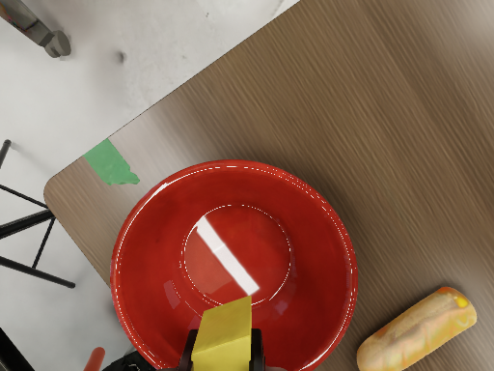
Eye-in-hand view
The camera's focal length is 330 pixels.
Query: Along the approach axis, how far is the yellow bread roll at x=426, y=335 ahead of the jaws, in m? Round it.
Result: roughly 0.07 metres
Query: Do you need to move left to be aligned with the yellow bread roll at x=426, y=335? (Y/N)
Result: N
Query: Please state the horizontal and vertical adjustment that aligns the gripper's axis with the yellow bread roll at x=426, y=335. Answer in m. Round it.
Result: right 0.15 metres; down 0.04 metres
